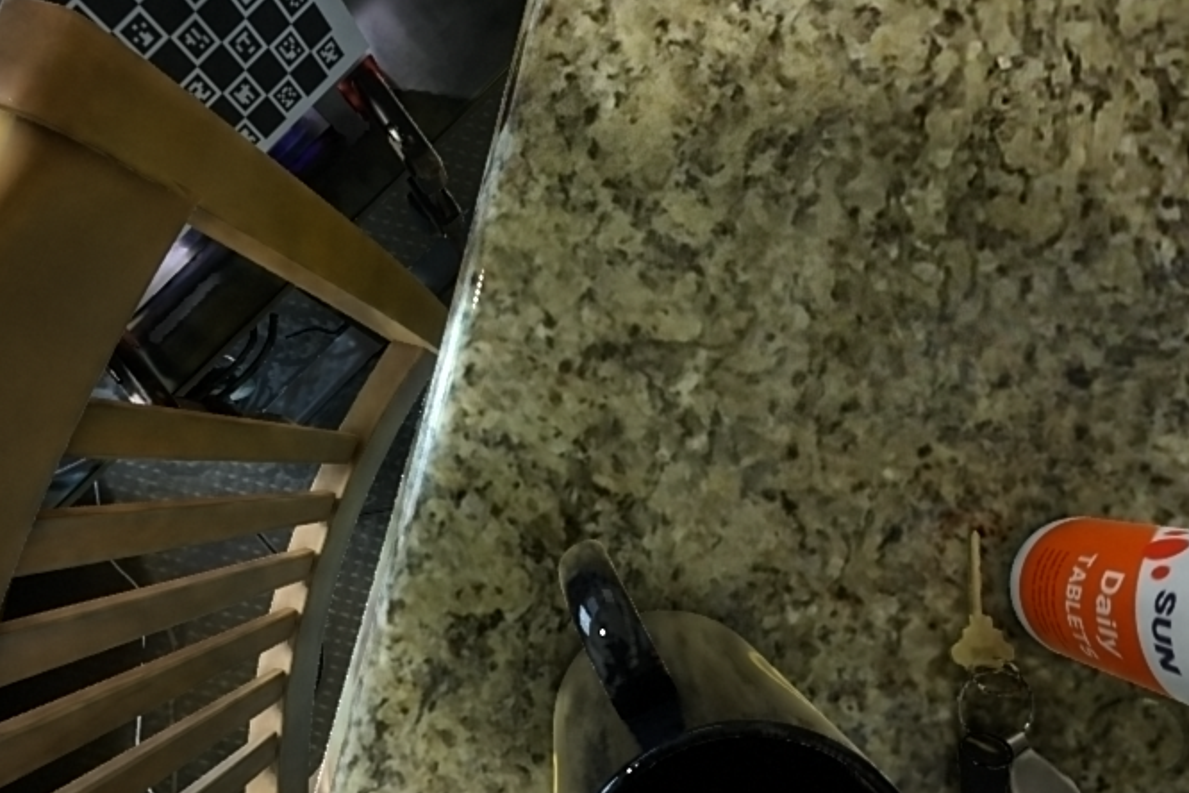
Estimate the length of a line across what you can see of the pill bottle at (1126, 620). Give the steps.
Physical span ≈ 4.9 cm
Edges: (1120, 678), (1138, 523)
Span in the image = √((1138 - 1120)² + (678 - 523)²) = 156 px
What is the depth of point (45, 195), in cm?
18.0
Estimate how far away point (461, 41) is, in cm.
46.4
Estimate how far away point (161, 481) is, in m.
1.20
